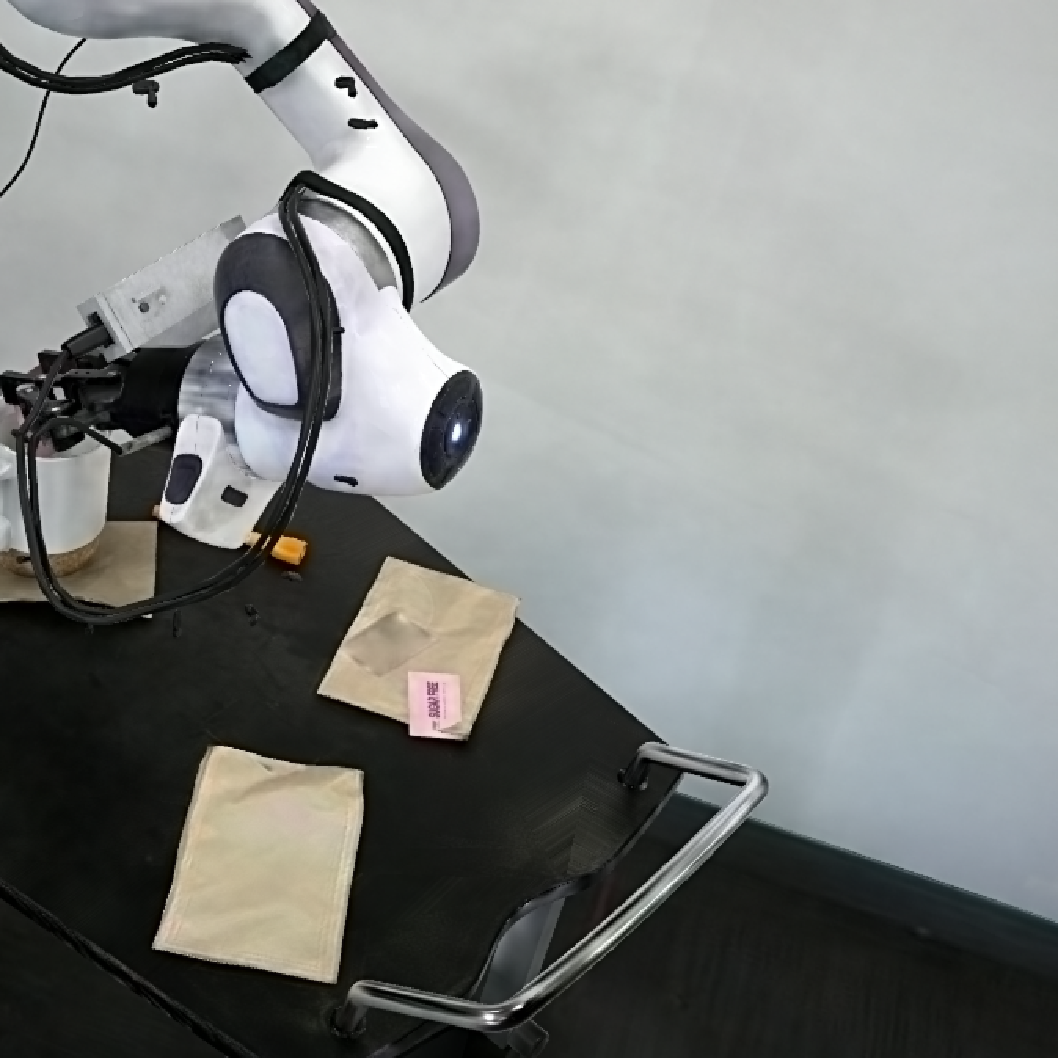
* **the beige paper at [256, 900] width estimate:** 10.7 centimeters
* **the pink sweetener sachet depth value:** 121.1 centimeters
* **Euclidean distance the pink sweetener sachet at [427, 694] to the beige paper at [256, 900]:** 21.7 centimeters
